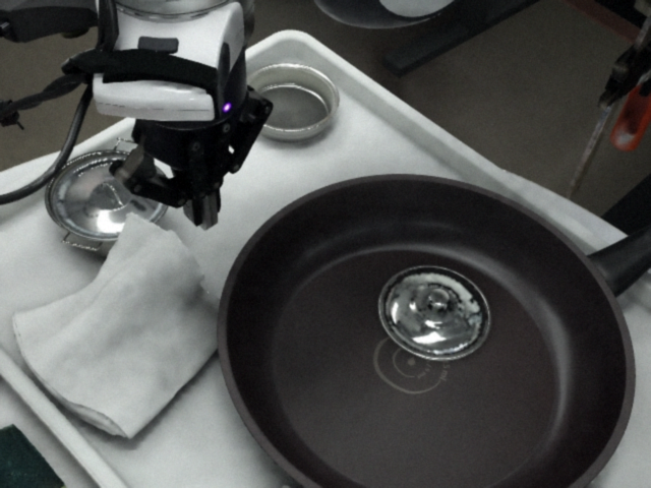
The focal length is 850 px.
[request] Looking at this photo, what's the depth of the white tea towel seen at [146, 324]? Answer in millimeters.
[reply] 650
[request] Could you estimate how far the frying pan seen at [496, 426] is from the camera? Answer in millimeters.
[reply] 649
[request] Estimate the true distance between the white tea towel seen at [146, 324] and the point at [348, 398]. Answer in millimeters.
[reply] 164
[request] Report the depth value at the point at [403, 221]. Answer in millimeters.
[reply] 752
